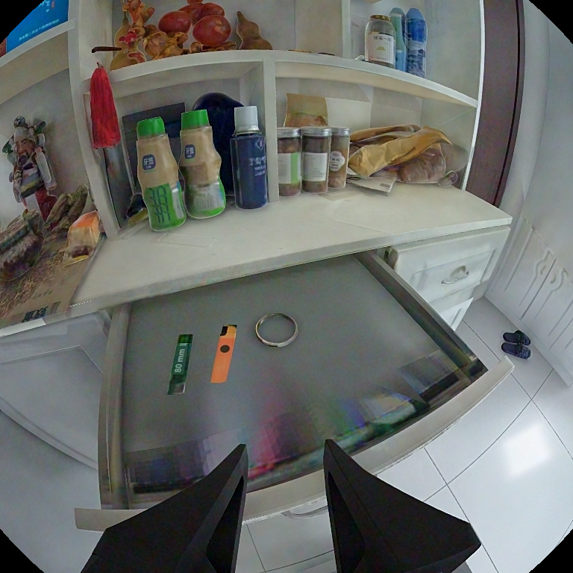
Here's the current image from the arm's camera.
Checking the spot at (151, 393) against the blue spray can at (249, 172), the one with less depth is the spot at (151, 393).
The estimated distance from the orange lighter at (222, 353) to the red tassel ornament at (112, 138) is 12.3 inches.
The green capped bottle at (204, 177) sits 13.2 inches from the camera.
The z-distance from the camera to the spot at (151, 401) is 8.4 inches.
